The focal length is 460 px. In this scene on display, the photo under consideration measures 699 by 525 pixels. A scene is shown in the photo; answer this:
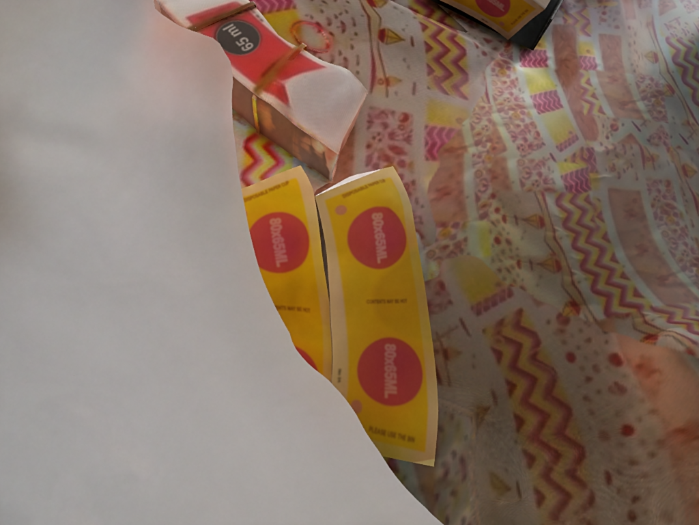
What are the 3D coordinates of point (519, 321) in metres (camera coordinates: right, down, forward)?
(0.138, 0.048, 0.372)

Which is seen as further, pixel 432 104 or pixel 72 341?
pixel 432 104

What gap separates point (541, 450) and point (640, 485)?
0.07m

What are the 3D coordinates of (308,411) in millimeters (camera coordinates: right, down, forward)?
(-13, 46, 143)

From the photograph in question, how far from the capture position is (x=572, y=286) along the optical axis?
38.3 cm

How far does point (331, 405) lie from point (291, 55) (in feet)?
0.98

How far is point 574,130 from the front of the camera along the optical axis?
42.8cm

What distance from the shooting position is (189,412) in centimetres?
14.7

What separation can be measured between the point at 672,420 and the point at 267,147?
1.218 feet

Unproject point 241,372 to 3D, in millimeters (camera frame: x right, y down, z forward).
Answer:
(-35, 36, 149)

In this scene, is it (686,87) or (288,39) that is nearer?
(288,39)

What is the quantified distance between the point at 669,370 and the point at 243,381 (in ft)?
1.09

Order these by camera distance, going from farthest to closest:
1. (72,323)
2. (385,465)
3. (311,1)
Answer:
(311,1), (72,323), (385,465)

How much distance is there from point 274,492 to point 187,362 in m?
0.05

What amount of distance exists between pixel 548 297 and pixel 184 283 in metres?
0.31

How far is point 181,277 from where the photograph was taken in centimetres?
15.9

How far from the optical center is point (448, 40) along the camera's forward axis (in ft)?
1.44

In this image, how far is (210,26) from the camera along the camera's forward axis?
14.06 inches

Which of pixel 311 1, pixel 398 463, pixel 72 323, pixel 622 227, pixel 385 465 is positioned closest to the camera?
pixel 385 465

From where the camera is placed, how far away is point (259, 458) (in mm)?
141

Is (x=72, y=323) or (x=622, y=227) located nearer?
(x=72, y=323)

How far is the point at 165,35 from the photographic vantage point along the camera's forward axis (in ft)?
0.53

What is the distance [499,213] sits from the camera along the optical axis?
0.40 m
